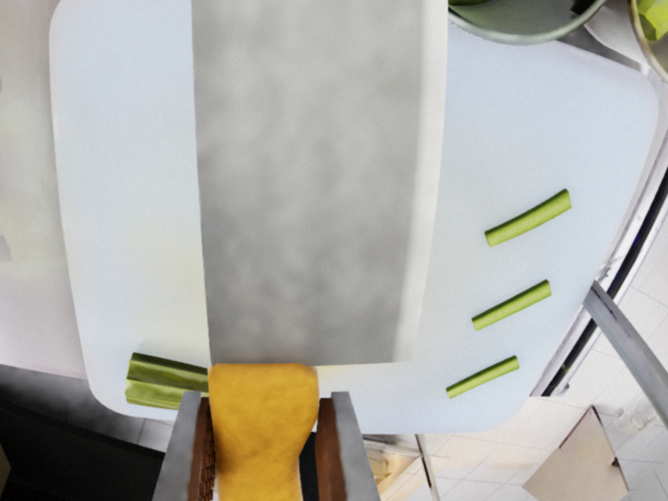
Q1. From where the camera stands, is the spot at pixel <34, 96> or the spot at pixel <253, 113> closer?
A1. spot at pixel <253, 113>

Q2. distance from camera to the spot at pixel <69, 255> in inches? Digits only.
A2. 11

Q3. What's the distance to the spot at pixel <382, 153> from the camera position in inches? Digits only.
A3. 3

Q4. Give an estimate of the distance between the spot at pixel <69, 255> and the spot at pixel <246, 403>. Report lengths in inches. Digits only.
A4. 10

